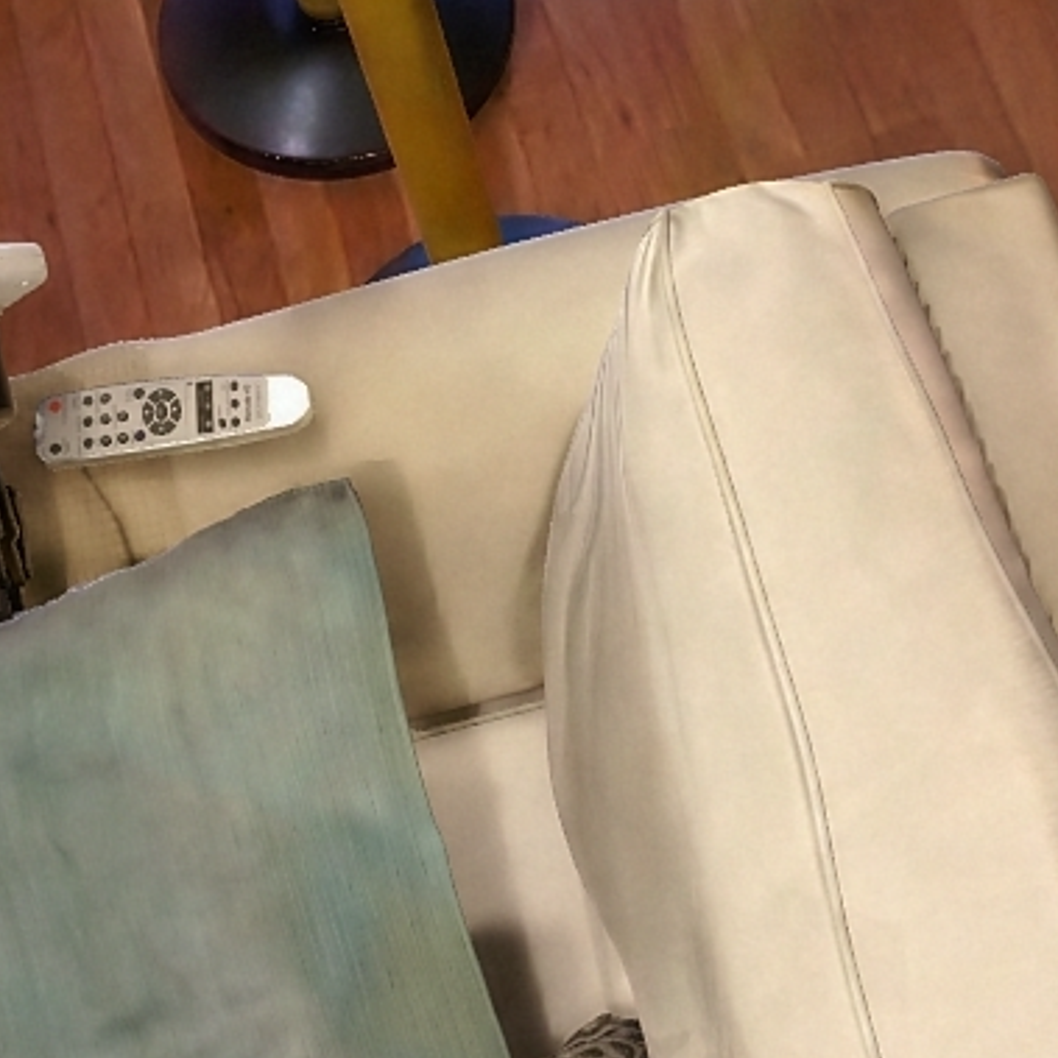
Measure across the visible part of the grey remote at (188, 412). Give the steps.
Real span ≈ 17.0 cm
Edges: (33, 435), (312, 395)
Span in the image = √((312 - 33)² + (435 - 395)²) = 282 px
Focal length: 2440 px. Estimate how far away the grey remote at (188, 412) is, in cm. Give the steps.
Distance from the camera = focal length · real span / span in the image = 2440 · 17.0 / 282 = 147.1 cm
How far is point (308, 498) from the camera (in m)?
1.284
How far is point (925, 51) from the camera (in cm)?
237.0
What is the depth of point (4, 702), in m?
1.222
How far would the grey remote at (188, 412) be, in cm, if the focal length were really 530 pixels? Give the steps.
Distance from the camera = focal length · real span / span in the image = 530 · 17.0 / 282 = 32.0 cm
